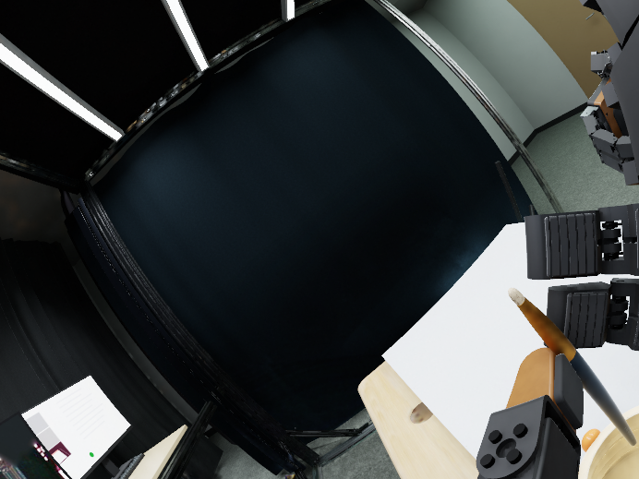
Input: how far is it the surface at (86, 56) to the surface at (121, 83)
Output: about 27.4 cm
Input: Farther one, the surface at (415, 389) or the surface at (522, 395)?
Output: the surface at (415, 389)
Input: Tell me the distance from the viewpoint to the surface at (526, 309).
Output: about 7.4 cm
